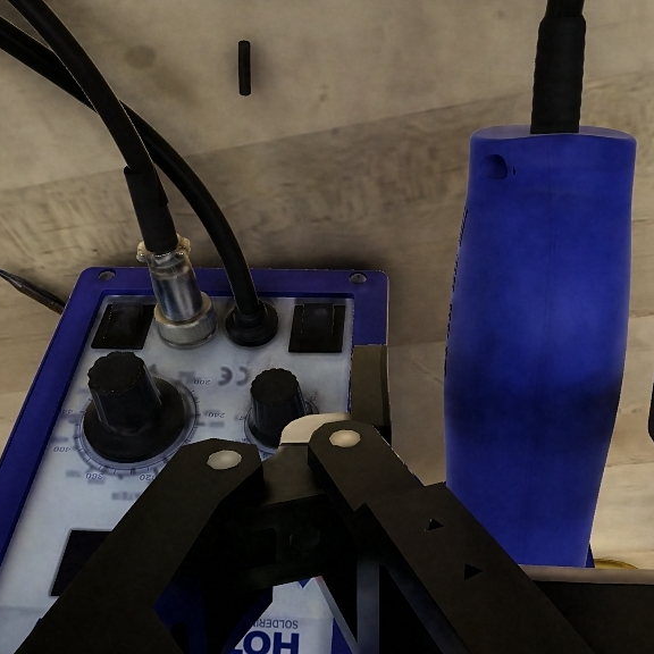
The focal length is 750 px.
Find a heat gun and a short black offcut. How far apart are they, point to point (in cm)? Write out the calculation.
Heat gun: at (556, 400), depth: about 14.2 cm
Short black offcut: at (243, 45), depth: about 18.8 cm
Gap in the image plane: about 10.6 cm
Depth gap = 18.8 - 14.2 = 4.6 cm
Distance = sqrt(gap in the image plane^2 + depth gap^2) = sqrt(10.6^2 + 4.6^2) = 11.6 cm
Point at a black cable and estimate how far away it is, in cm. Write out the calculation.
Pixel: (224, 245)
Opposite edges: (154, 128), (257, 308)
Apparent size = sqrt((257 - 154)^2 + (308 - 128)^2) = 207 px
True size: about 5.7 cm
Depth = focal length * true size / apparent size = 750 * 5.7 / 207 = 20.7 cm
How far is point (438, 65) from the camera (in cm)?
19.2
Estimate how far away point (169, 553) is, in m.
0.094
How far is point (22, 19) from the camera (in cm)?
19.0
